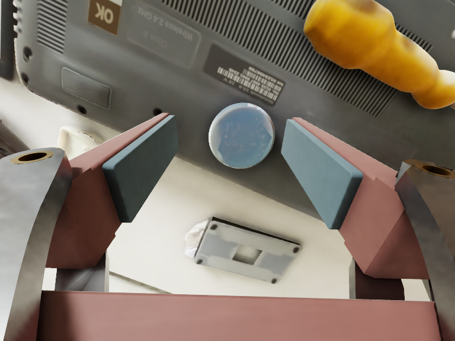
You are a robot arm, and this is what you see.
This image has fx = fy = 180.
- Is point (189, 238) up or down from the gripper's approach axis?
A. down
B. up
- A.
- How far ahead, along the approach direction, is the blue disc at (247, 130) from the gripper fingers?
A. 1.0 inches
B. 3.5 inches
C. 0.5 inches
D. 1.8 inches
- C.
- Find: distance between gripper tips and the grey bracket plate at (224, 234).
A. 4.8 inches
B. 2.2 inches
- A.
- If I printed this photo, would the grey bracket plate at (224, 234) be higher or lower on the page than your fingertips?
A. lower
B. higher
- A.
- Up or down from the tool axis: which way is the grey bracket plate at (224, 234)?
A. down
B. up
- A.
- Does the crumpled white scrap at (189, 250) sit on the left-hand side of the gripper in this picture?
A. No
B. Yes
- B.
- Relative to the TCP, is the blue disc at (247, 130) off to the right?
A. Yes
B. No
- A.
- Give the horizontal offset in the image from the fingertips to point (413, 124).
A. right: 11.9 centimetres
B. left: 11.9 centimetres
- A.
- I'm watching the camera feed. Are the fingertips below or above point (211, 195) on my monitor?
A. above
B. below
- A.
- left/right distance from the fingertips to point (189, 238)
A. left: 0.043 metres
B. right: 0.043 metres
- A.
